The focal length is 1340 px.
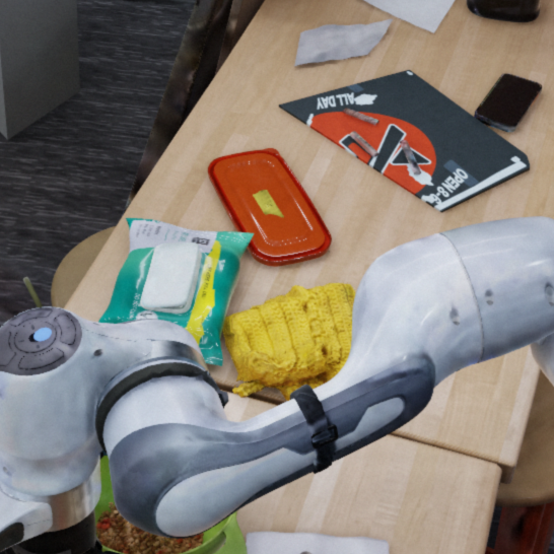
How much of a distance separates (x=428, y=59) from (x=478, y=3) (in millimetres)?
173

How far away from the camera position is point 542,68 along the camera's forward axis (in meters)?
2.193

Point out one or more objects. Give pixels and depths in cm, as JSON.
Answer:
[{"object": "red food tub lid", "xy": [270, 214], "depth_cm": 185.9}]

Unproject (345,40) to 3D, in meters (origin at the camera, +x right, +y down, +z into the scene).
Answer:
(0.113, -0.390, 2.205)

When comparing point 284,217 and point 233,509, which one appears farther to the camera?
point 284,217

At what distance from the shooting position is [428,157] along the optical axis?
1.990m

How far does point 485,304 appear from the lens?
104.8 centimetres

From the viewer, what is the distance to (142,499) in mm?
961

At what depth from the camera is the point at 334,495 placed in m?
1.527

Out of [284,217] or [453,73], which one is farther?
[453,73]

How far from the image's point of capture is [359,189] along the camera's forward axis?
193.5 cm

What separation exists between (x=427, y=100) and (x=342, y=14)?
0.912ft

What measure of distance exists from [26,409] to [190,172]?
98.7cm

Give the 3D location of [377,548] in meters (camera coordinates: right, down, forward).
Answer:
(0.110, 0.297, 1.472)

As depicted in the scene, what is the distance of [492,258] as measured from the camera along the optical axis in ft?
3.466

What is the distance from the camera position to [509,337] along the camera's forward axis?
1.067 m

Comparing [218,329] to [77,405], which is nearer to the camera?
[77,405]

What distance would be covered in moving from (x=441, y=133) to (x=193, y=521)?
1.174 metres
